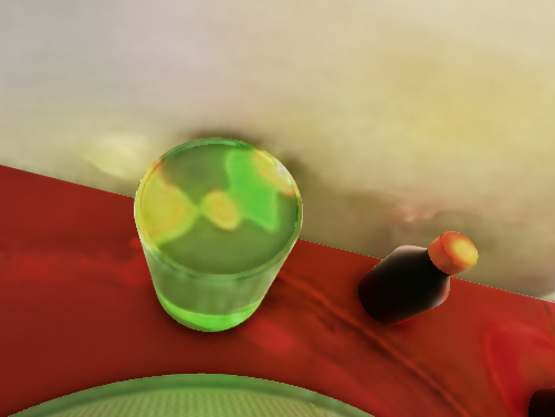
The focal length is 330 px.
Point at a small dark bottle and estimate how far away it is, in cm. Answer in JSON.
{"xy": [412, 294], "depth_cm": 19.5}
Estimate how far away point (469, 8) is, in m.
0.12
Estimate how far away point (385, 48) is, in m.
0.13
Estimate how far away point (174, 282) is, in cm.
15.0
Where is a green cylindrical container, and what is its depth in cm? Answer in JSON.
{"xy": [230, 247], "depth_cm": 14.8}
